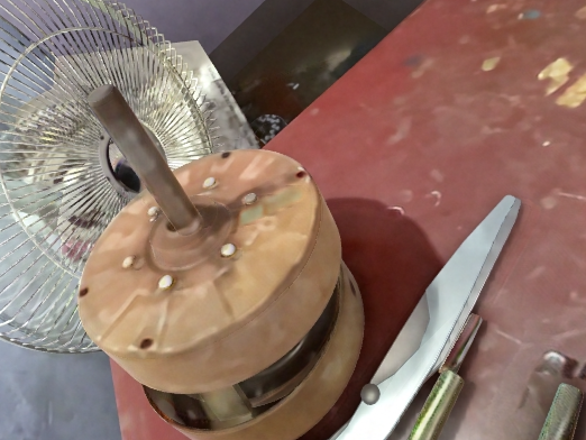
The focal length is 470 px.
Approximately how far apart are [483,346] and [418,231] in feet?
0.25

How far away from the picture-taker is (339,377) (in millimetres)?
237

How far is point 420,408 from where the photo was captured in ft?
0.77

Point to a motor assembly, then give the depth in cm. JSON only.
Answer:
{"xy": [189, 319], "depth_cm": 19.6}

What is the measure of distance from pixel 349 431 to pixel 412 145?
18.3 centimetres

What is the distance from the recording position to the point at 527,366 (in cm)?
21.9

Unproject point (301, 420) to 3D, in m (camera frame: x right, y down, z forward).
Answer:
(0.004, 0.097, 0.227)

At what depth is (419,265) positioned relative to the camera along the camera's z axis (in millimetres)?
272

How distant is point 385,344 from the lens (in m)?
0.26

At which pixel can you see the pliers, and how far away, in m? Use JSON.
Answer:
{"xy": [419, 434], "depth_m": 0.216}

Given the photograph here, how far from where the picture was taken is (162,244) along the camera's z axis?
22.1 centimetres

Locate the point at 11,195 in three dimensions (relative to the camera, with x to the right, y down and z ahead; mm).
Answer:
(-637, -55, 1049)

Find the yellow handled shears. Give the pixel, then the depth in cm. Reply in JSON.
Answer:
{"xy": [446, 296], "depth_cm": 24.7}

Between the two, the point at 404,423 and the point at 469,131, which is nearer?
the point at 404,423

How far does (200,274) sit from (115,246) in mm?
65

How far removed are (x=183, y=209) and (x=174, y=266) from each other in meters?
0.03

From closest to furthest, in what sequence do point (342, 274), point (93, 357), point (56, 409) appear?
point (342, 274) < point (56, 409) < point (93, 357)

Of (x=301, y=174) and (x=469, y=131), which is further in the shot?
(x=469, y=131)

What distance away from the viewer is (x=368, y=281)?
0.936 feet

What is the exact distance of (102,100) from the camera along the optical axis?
17.5 cm
